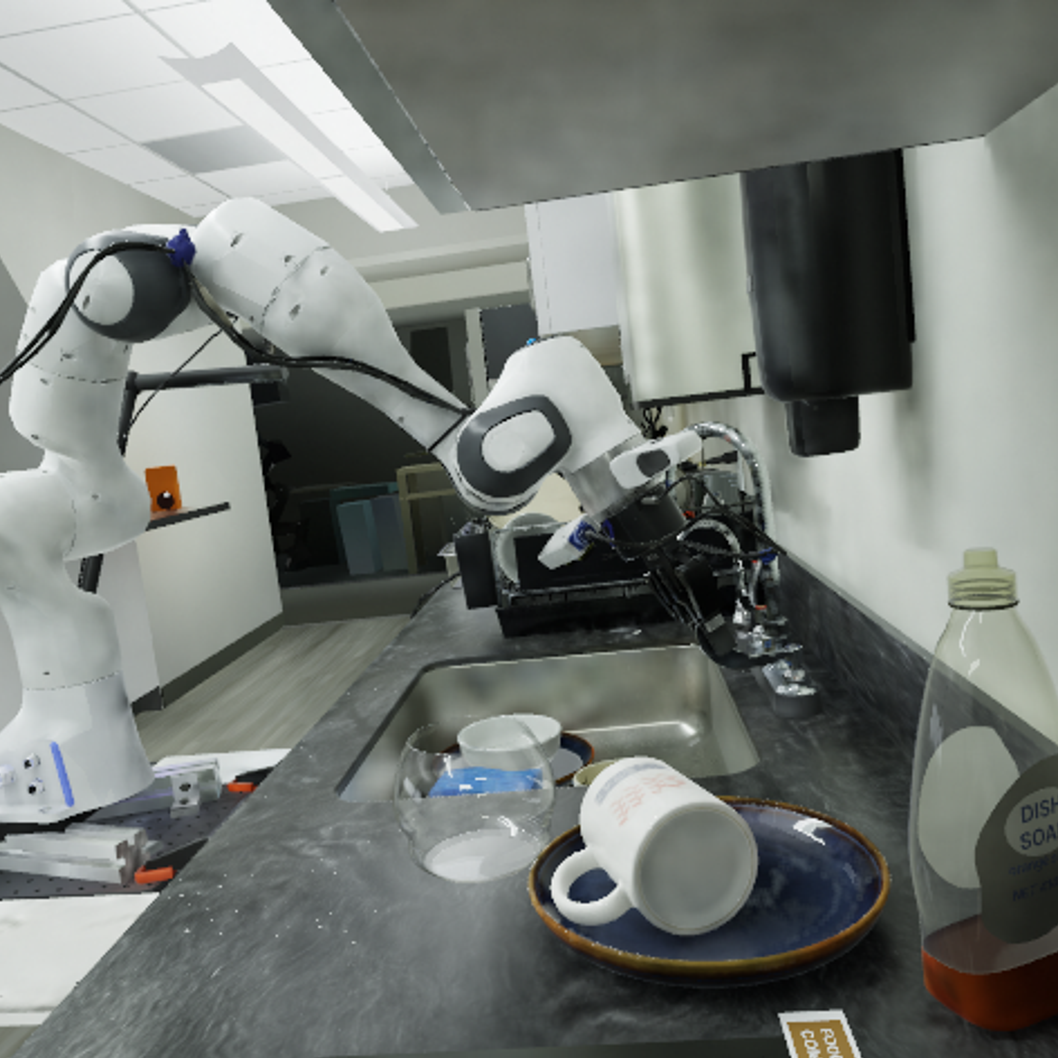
(1) Edge to edge, how wide is the clear glass bowl seen at 442,790 in inches?
Solution: 5
(2) Please determine how far apart the white printed mug seen at 691,834 and the clear glass bowl seen at 442,790 are. I need it in inches.
Solution: 7
(3) Give me the direct distance from the tap spout seen at 698,429 to the dish soap bottle seen at 1016,897. I need it in inches.
Solution: 28
(4) Who's farther from the camera here, the clear glass bowl seen at 442,790 or the dish soap bottle seen at 1016,897?
Solution: clear glass bowl
